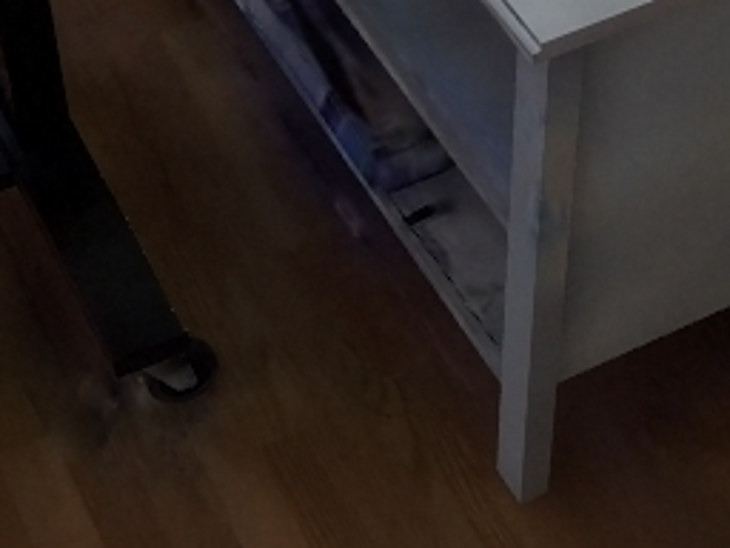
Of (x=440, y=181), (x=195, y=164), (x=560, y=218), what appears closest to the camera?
(x=560, y=218)

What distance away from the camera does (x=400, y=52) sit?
6.182 feet

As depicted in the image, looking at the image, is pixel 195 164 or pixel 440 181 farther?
pixel 195 164

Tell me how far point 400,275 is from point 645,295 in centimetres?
35.3

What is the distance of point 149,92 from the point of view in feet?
7.549

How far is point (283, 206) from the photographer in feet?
7.192

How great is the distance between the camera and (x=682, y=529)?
6.332 ft

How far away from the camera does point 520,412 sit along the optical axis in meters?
1.852

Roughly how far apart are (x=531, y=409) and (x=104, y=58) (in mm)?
752

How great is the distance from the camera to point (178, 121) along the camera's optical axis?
89.48 inches

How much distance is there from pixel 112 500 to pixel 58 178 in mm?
316

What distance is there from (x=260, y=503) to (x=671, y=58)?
61.4 cm

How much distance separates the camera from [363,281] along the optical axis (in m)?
2.126

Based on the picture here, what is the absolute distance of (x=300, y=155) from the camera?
7.341 feet

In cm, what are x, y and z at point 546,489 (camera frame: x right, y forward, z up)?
(17.0, 195.5, -20.2)

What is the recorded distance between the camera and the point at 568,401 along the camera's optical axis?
6.646 ft

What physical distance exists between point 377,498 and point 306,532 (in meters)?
0.075

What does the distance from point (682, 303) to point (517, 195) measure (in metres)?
0.302

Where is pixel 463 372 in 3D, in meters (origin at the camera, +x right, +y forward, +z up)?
(0.097, 2.051, -0.097)

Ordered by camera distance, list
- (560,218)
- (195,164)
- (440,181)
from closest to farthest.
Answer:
(560,218) → (440,181) → (195,164)

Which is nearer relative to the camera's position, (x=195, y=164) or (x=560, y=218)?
(x=560, y=218)

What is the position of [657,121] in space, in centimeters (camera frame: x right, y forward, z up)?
(23.5, 166.8, 12.3)
